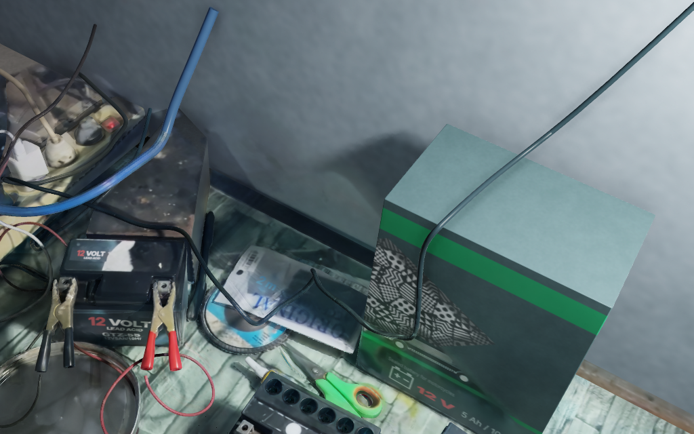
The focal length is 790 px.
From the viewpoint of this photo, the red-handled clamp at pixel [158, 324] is 729 mm away.
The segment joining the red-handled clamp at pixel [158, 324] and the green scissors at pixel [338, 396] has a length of 189 mm.
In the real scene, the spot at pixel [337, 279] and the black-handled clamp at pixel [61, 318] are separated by 283 mm, point to point.
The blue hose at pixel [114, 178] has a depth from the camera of 813 mm.
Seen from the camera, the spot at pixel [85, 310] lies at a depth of 755 mm.
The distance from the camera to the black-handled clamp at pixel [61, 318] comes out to 725 mm.
